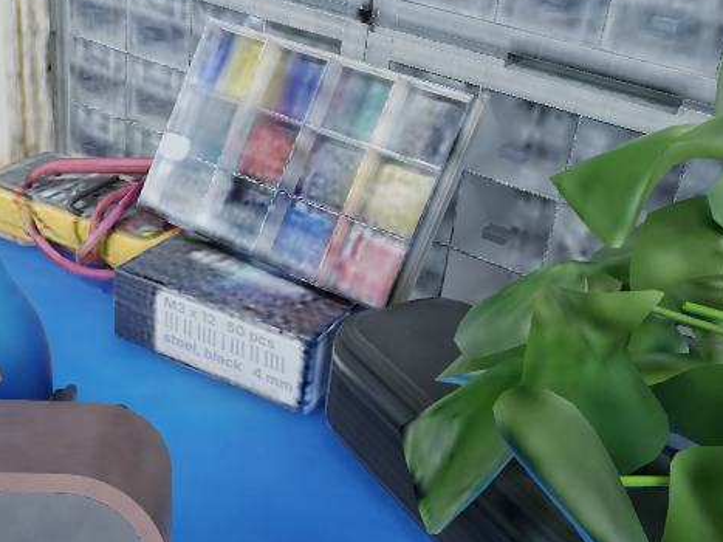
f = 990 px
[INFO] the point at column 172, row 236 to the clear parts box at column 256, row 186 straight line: 3.0 in
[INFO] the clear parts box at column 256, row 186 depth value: 24.0 in
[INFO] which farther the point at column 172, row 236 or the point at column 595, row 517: the point at column 172, row 236
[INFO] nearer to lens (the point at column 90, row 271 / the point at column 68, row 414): the point at column 68, row 414
